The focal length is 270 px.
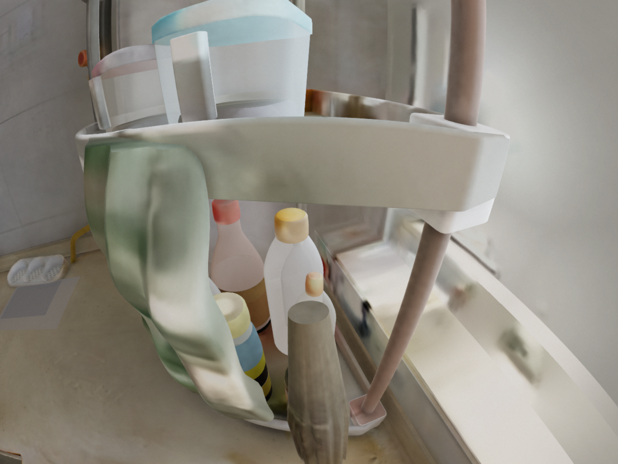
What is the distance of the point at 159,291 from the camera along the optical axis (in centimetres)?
7.6

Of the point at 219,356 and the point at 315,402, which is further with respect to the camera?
the point at 315,402

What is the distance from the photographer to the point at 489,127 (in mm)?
97

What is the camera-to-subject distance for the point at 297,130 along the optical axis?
0.082m

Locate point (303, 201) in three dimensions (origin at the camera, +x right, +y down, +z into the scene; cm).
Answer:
(-0.2, -1.1, 9.6)

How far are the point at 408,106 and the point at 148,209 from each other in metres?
0.150

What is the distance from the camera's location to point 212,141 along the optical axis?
8.8 centimetres

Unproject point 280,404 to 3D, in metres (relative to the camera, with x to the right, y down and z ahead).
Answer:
(-0.035, 0.211, 0.281)

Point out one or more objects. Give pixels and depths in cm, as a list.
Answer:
- green cloth (156, 212): 7.7 cm
- flat grey rectangular sheet (25, 306): 36.0 cm
- white storage rack (377, 165): 8.6 cm
- white perforated tray (32, 270): 47.6 cm
- brush handle (325, 401): 15.2 cm

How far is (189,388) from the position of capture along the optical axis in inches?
5.61

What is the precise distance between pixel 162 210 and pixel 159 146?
29mm

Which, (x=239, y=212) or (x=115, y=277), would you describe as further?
(x=239, y=212)

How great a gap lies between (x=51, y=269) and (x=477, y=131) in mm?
883

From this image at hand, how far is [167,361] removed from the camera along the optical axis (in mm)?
123

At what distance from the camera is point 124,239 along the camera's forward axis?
0.267 ft

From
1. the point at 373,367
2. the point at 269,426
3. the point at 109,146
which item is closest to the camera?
the point at 109,146

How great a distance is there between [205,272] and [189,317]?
17 mm

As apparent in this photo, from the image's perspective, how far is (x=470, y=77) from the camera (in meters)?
0.081
